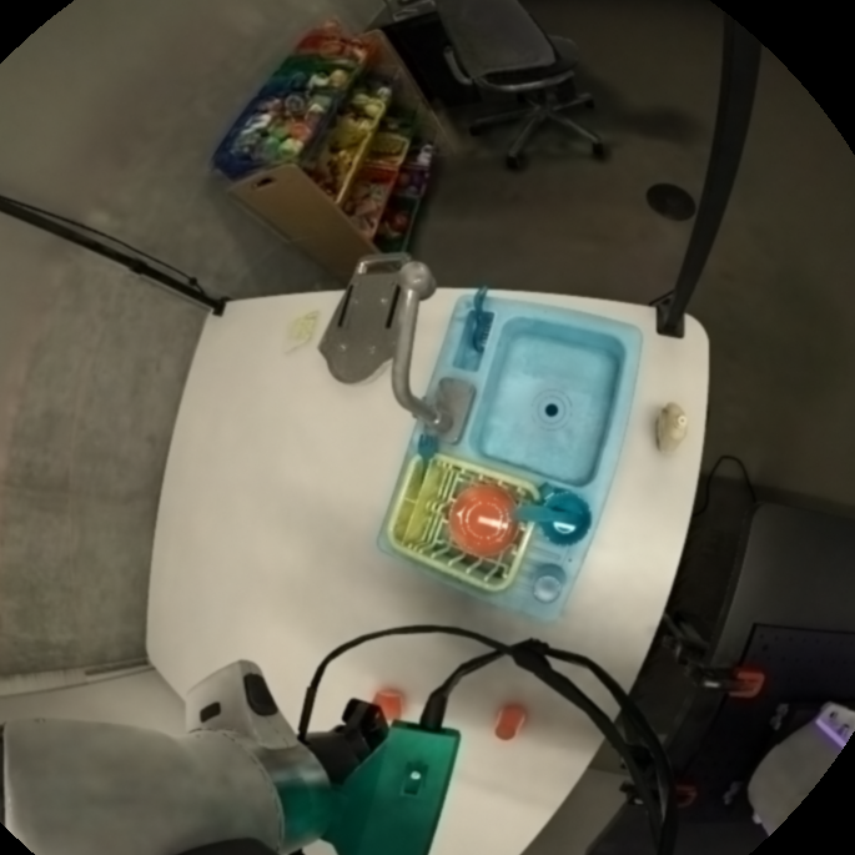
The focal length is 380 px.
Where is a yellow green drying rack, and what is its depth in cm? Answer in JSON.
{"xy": [418, 503], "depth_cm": 48.7}
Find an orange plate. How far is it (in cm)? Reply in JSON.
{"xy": [477, 514], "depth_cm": 49.9}
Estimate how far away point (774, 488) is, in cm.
73.0
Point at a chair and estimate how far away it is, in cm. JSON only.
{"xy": [493, 33], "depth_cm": 73.0}
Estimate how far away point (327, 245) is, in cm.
116.0
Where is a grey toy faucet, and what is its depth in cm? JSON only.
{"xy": [446, 407], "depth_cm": 47.7}
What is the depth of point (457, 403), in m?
0.471
